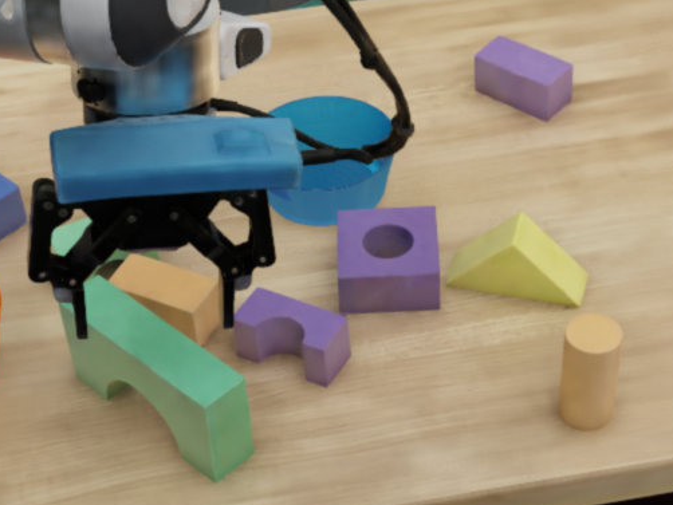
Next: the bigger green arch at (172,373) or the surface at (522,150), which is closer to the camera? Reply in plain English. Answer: The bigger green arch at (172,373) is in front.
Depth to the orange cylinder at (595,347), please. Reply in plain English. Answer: About 107.8 cm.
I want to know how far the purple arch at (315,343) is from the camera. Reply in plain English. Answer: It's roughly 114.9 cm from the lens.
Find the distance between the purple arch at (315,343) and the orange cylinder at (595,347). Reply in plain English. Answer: It's about 19.8 cm.
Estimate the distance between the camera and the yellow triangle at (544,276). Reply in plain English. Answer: 120.4 cm or so.
